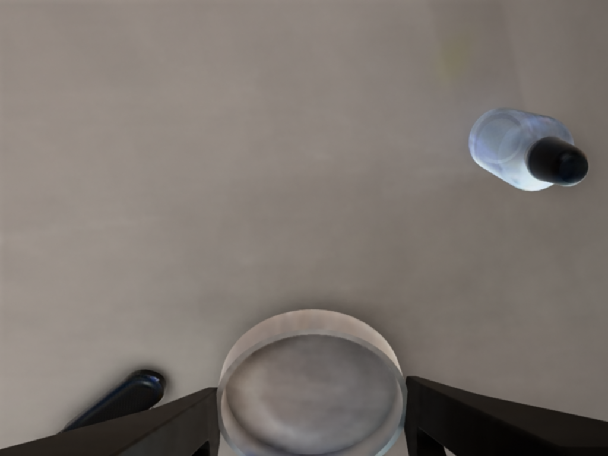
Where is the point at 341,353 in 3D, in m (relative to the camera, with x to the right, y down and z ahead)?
(0.009, 0.031, 0.134)

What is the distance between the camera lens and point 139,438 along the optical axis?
77mm

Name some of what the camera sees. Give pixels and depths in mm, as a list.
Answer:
- round lid [349,376]: 137 mm

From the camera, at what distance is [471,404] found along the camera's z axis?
8.9 cm

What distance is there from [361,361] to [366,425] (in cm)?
2.1

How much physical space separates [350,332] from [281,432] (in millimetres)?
40

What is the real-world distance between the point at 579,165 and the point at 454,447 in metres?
0.058

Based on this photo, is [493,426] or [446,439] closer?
[493,426]

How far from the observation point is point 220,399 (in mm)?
130

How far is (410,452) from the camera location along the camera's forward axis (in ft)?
0.415

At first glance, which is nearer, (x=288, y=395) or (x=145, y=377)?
(x=288, y=395)

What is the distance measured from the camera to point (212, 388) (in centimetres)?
12.9

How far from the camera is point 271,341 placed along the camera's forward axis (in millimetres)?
124

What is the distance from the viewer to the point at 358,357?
0.442 feet

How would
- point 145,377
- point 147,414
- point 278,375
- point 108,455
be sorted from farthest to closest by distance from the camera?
point 145,377 → point 278,375 → point 147,414 → point 108,455

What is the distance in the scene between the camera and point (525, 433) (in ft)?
0.223

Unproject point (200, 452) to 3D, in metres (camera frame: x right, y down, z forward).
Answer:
(-0.023, 0.050, 0.121)

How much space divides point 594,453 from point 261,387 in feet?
0.300
